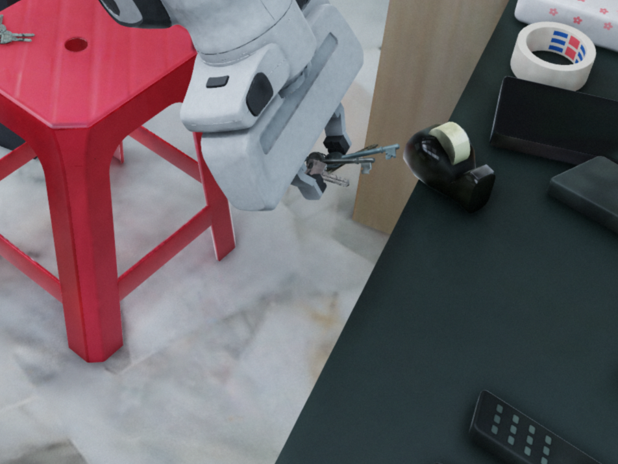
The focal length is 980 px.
As the crow flies, the red plastic stool seen at (45,99) to the black box seen at (569,112) is 67cm.
From where the picture was taken, the black tape dispenser seen at (431,145) is about 101cm away.
The camera sees the keys seen at (333,162) at a depth of 86cm.
The white tape roll seen at (570,42) and the keys seen at (333,162) sit about 47cm from each other.
Looking through the camera, point (185,208) is about 177cm away.
